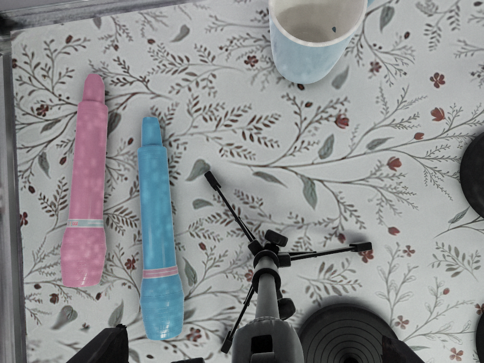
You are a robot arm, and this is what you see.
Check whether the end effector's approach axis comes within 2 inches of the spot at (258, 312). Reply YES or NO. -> YES.
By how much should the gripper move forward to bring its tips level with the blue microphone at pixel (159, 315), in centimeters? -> 17.0 centimeters.
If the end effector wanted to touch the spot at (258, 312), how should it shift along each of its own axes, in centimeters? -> Right by 0.2 centimeters; down by 2.5 centimeters; forward by 3.6 centimeters.
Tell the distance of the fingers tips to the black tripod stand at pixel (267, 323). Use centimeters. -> 0.9 centimeters.
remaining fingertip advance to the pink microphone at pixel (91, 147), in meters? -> 0.275 meters.
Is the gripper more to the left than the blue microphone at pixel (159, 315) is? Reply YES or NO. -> NO.
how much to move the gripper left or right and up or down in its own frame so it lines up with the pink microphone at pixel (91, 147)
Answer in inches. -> Left by 7.2 inches; down by 2.1 inches.
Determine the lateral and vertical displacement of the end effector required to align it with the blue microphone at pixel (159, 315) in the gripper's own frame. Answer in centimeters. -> Left by 9.4 centimeters; down by 18.8 centimeters.
